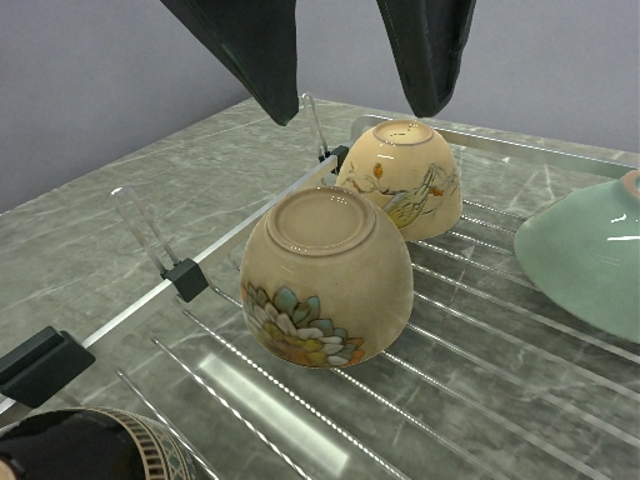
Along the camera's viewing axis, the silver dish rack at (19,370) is 13.6 cm out.
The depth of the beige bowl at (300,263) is 14.5 cm.
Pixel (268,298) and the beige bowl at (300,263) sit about 2.6 cm from each other.
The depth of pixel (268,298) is 15.3 cm.
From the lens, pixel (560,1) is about 35.7 cm away.
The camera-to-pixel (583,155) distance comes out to 21.0 cm.
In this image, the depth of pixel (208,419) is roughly 19.2 cm.
